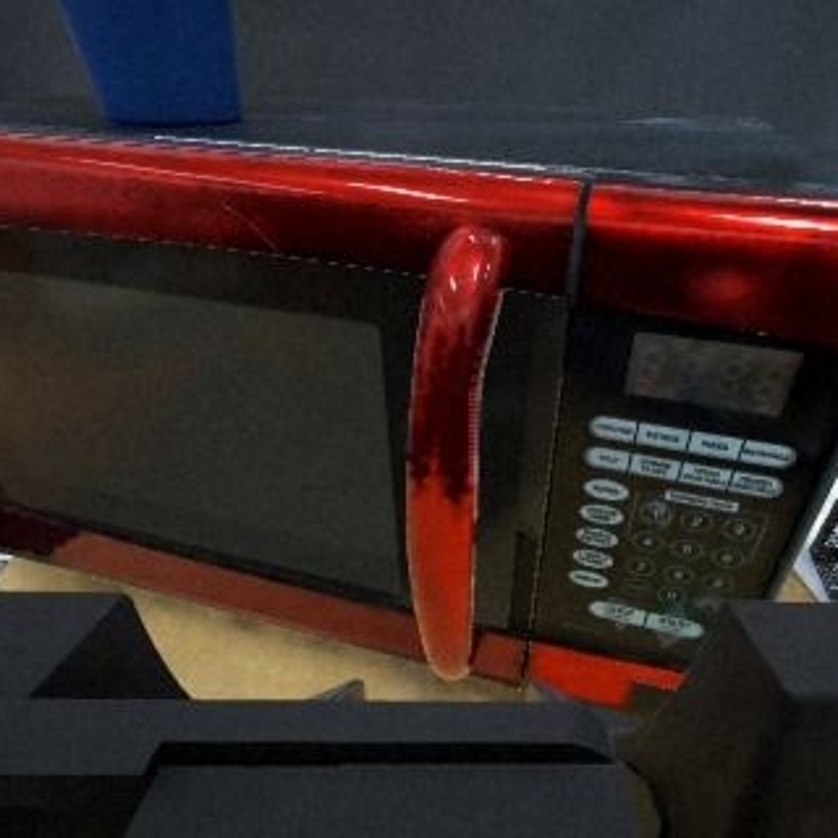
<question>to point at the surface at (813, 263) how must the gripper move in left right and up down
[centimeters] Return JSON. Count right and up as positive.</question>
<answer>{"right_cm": 10.5, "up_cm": 10.6}</answer>
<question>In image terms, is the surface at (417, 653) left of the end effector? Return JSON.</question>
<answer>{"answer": true}</answer>
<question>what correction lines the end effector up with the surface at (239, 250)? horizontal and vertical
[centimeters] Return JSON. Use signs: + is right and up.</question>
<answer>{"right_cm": -7.6, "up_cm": 10.4}</answer>
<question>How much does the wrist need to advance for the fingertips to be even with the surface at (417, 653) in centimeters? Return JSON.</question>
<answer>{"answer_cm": 12.3}</answer>
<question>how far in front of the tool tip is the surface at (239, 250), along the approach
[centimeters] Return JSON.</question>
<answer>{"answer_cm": 10.3}</answer>
